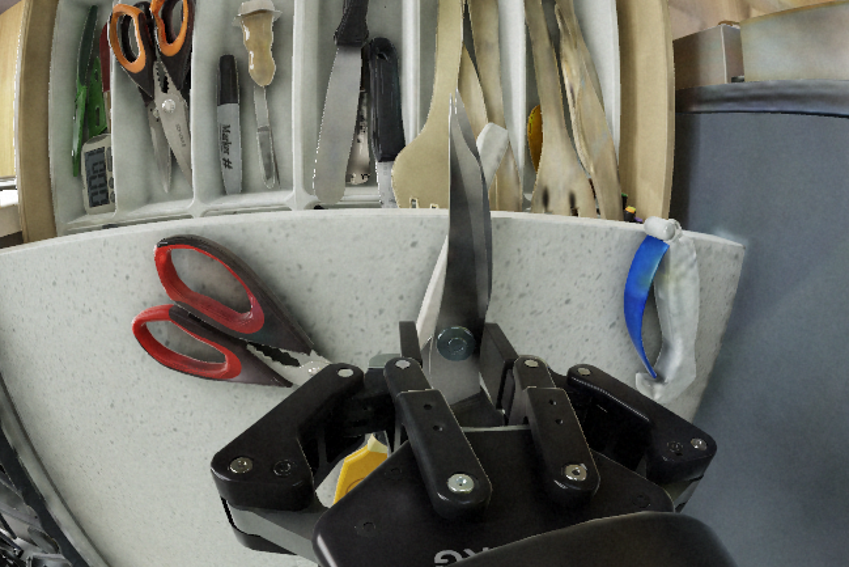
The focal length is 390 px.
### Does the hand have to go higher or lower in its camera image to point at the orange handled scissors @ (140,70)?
up

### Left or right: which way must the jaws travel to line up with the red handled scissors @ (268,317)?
left

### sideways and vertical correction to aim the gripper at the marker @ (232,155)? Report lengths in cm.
left 16.7 cm, up 9.6 cm

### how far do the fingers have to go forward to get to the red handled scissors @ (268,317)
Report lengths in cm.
4.2 cm

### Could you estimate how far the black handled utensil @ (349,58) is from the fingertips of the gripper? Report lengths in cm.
26.1 cm

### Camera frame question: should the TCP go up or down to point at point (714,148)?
up

